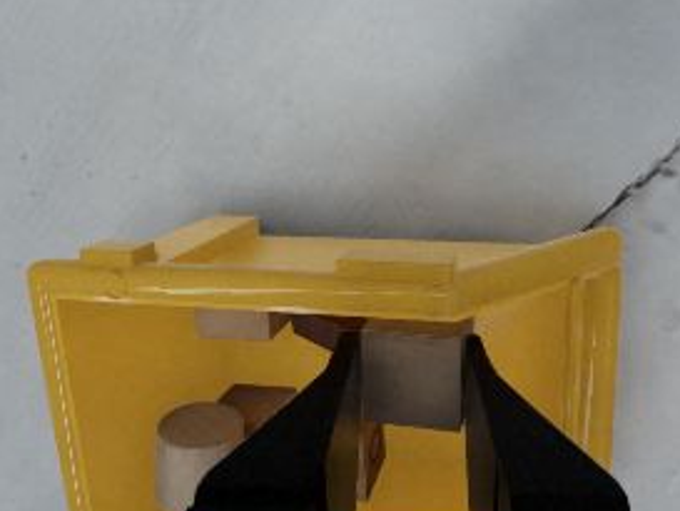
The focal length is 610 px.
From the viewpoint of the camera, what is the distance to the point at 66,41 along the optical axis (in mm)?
259

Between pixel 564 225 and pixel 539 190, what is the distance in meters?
0.016

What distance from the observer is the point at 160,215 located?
0.271 m

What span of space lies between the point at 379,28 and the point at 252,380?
0.157 m

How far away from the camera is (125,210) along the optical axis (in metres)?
0.275

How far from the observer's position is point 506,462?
0.122 meters

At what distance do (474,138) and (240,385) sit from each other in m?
0.147

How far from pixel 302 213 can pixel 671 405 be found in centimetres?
16.2

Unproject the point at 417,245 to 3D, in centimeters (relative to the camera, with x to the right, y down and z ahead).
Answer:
(3.1, -0.5, 22.9)

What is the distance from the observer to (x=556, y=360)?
0.227 metres

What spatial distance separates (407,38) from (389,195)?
0.193ft

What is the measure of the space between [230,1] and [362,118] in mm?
66

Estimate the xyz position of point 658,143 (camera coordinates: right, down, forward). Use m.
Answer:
(0.113, -0.040, 0.200)

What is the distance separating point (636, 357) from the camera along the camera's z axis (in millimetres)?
223

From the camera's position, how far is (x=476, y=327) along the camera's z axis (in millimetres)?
237

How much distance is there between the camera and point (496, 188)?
0.222 meters

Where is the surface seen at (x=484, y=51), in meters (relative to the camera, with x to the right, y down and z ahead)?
(0.053, -0.074, 0.209)

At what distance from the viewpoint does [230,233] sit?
0.771ft
